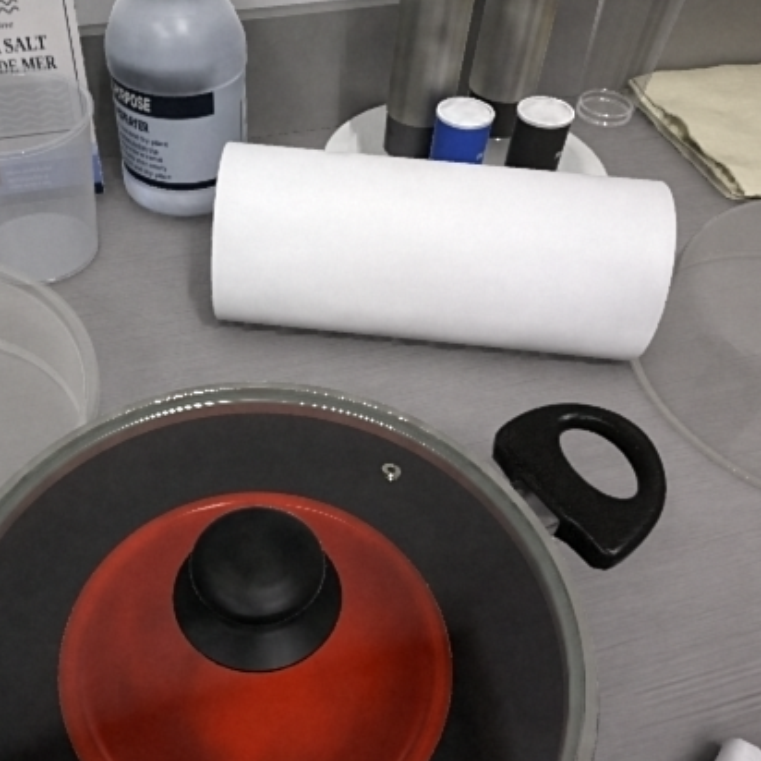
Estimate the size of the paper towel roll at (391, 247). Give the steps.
Actual size ≈ 27.9 cm
Edge pixels: (212, 231), (672, 273)
Apparent size = √((672 − 212)² + (273 − 231)²) = 462 px
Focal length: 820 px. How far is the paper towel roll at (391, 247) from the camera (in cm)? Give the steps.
Distance from the camera = focal length × actual size ÷ apparent size = 820 × 27.9 ÷ 462 = 49.5 cm
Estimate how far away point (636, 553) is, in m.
0.456
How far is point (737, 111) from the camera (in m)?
0.747
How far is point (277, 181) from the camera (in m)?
0.503
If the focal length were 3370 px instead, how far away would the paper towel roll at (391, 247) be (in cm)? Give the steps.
Distance from the camera = focal length × actual size ÷ apparent size = 3370 × 27.9 ÷ 462 = 203.5 cm
